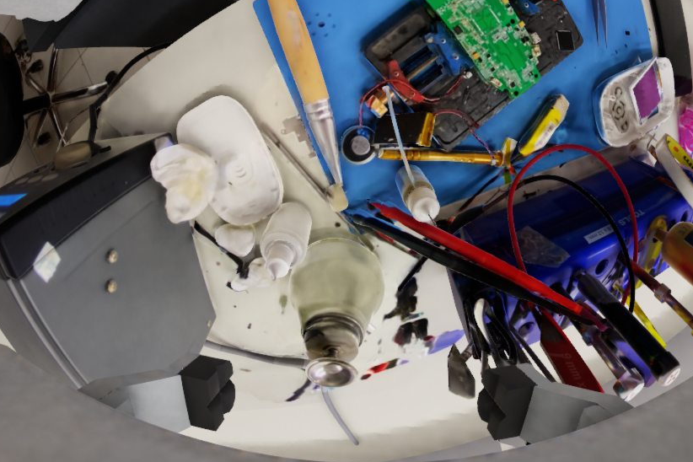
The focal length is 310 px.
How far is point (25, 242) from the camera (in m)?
0.078
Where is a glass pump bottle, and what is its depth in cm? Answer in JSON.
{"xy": [323, 270], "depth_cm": 22.5}
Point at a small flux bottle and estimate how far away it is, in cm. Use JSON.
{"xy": [406, 174], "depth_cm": 20.9}
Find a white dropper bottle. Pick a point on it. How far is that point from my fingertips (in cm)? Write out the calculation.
Where the fingertips would meet: pixel (357, 390), depth ≈ 8.3 cm
White dropper bottle: pixel (283, 223), depth ≈ 20.8 cm
Ahead = object depth - fingertip depth = 20.8 - 8.3 = 12.5 cm
Right of the fingertips ≈ -5.0 cm
Down from the fingertips ≈ -5.0 cm
Straight-line distance = √(ahead² + right² + down²) = √(12.5² + (-5.0)² + (-5.0)²) = 14.4 cm
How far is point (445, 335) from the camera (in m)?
0.321
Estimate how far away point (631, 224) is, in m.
0.156
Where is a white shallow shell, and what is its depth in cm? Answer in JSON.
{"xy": [246, 181], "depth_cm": 22.6}
